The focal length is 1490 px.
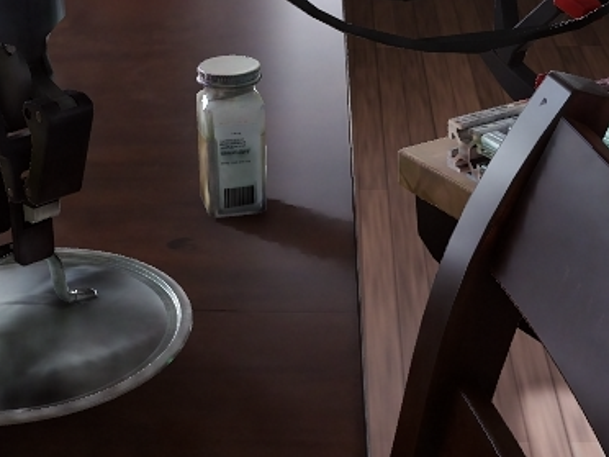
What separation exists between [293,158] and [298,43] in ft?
0.937

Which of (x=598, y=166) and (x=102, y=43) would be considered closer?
(x=598, y=166)

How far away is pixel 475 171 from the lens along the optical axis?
1046 mm

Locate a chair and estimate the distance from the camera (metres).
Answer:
[570, 199], 0.651 metres

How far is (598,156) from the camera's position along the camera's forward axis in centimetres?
64.1

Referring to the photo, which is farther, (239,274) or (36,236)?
(239,274)

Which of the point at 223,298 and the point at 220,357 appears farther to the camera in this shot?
the point at 223,298

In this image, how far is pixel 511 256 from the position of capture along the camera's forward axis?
68.2cm

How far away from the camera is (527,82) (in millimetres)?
1126

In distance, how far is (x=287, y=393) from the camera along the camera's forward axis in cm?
82.2

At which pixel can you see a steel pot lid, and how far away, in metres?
(108,310), 0.826 metres

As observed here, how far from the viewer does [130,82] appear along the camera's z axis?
4.257ft

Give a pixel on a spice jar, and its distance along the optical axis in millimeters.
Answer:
(243, 179), 1024 millimeters

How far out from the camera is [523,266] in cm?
67.1

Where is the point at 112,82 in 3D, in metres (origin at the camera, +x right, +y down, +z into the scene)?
(-0.169, -0.128, 1.298)

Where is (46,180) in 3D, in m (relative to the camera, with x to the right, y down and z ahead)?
(-0.127, -0.023, 0.730)

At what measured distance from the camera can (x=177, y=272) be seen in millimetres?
958

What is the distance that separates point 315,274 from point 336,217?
89 millimetres

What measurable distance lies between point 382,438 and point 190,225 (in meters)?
1.192

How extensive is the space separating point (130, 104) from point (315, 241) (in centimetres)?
31.5
